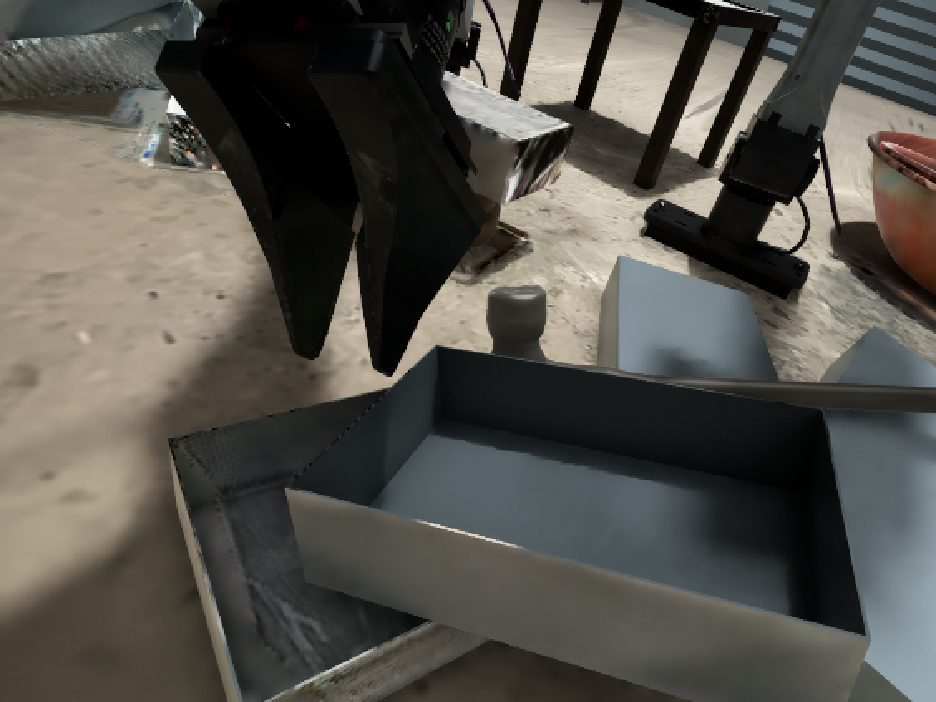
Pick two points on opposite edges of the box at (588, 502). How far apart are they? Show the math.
Physical size: about 21.2 cm
Edges: (347, 428), (859, 586)
Size in pixels = sqrt((859 - 347)^2 + (586 - 428)^2) = 536 px
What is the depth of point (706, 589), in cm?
24.5
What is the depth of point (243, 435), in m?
0.289
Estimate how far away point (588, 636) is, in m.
0.207
